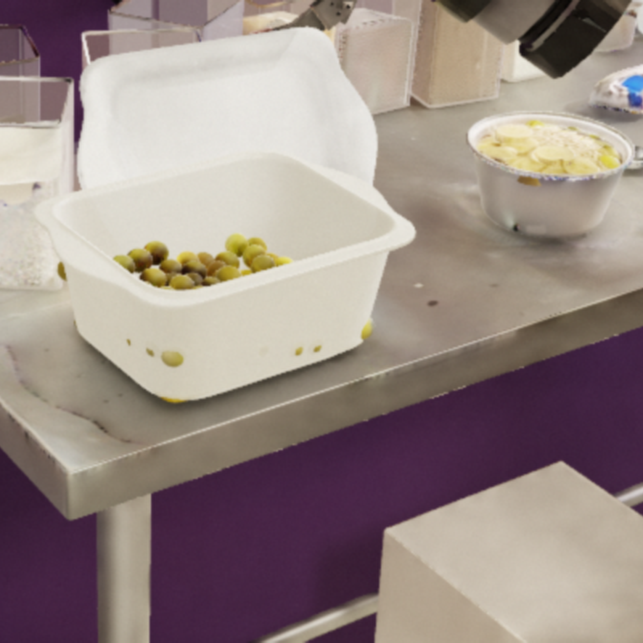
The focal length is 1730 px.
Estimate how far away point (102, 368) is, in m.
1.208
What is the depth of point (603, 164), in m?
1.393
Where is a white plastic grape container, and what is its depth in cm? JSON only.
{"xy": [343, 258], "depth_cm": 115.5}
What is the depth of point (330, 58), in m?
1.387
